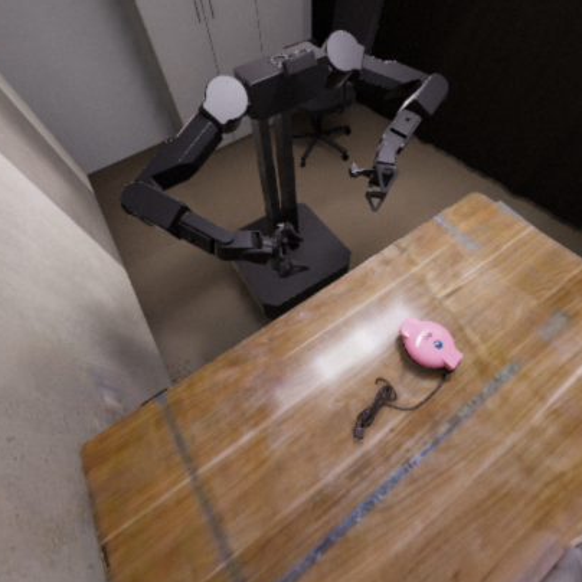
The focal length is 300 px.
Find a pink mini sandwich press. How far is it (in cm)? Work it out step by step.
Location: (419, 340)
Endpoints: (423, 368), (436, 322)
Span in pixels = √((436 − 423)² + (368 − 322)²) = 48 px
True span ≈ 12.2 cm
Distance = focal length × true span ÷ span in pixels = 300 × 12.2 ÷ 48 = 76.2 cm
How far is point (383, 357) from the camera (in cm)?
80.1
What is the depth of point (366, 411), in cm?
72.8
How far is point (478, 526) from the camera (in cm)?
60.8
